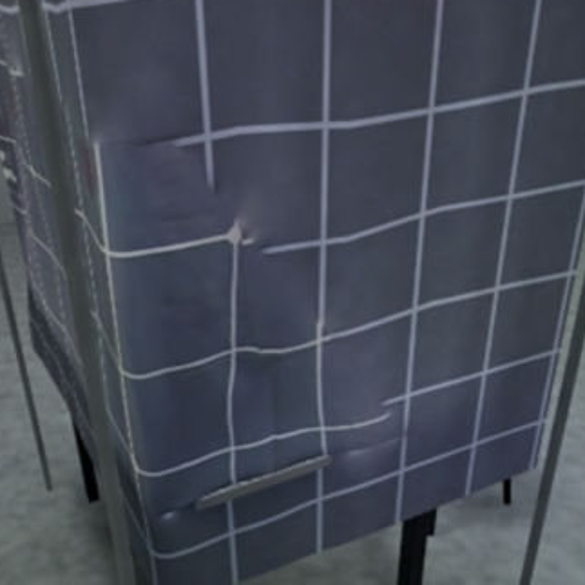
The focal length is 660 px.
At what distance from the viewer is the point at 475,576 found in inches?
69.15

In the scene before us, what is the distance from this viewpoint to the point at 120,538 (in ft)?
2.685

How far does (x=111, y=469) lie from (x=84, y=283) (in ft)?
0.813

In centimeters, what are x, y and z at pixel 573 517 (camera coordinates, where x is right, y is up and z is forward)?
(78.3, -64.5, 196.8)

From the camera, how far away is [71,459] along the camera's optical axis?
7.056ft

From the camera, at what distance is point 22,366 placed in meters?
1.810

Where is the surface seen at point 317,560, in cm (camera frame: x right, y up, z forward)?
(6.2, -73.5, 178.5)

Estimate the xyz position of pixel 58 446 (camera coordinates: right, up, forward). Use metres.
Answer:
(-0.830, -0.547, 2.212)

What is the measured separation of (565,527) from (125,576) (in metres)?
1.483

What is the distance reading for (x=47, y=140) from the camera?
606mm

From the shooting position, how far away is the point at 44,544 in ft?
5.904

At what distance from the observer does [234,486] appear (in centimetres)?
96.5

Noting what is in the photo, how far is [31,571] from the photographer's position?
1708 millimetres

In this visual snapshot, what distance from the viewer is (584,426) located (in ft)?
7.761
